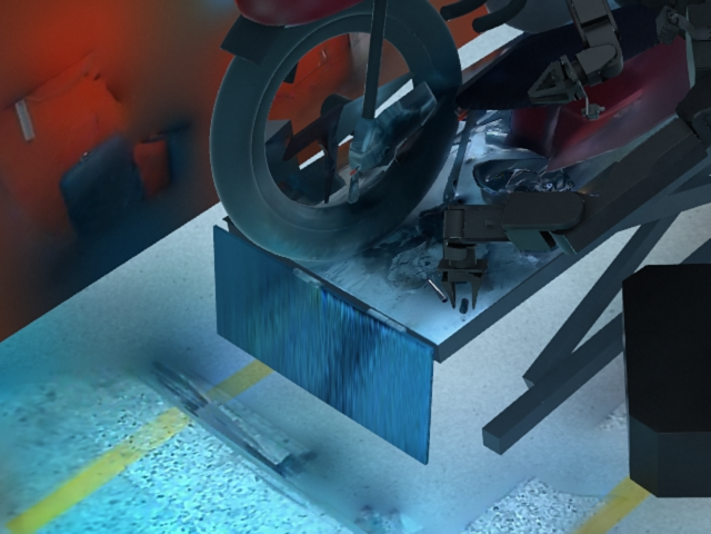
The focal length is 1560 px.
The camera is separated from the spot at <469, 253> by three hundred twenty-seven centimetres.
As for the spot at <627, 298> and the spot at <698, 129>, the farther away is the spot at <627, 298>.
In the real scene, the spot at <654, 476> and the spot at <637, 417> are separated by sixteen centimetres, point to point.
